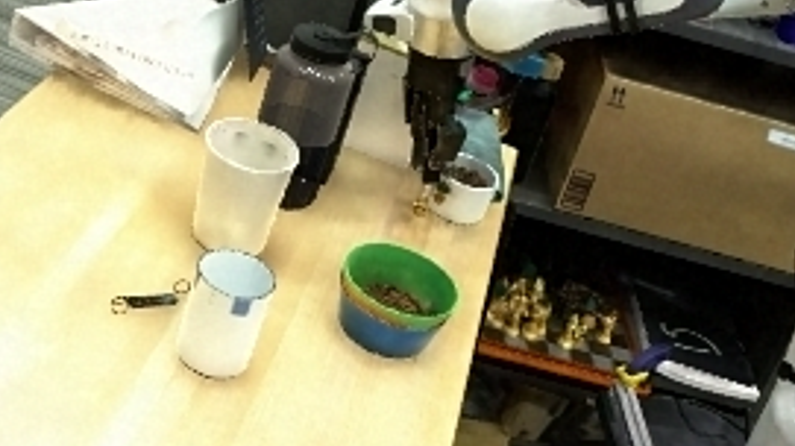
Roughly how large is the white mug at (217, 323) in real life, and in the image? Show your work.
Real span ≈ 11.8 cm
Edge pixels: (199, 375), (244, 252)
Span in pixels = √((244 − 199)² + (375 − 252)²) = 131 px
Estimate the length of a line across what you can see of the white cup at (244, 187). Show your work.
Real span ≈ 8.8 cm
Edge pixels: (199, 181), (284, 193)
Span in pixels = √((284 − 199)² + (193 − 181)²) = 86 px
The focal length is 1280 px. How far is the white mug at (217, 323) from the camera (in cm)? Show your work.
Distance = focal length × real span / span in pixels = 1280 × 11.8 / 131 = 115.3 cm
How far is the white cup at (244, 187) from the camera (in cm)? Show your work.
Distance = focal length × real span / span in pixels = 1280 × 8.8 / 86 = 131.0 cm
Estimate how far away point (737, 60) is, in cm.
230.4
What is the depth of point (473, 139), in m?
1.684
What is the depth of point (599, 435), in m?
2.369
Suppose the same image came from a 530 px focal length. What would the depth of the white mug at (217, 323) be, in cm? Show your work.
Distance = focal length × real span / span in pixels = 530 × 11.8 / 131 = 47.7 cm
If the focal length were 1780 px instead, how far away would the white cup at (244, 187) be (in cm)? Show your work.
Distance = focal length × real span / span in pixels = 1780 × 8.8 / 86 = 182.1 cm
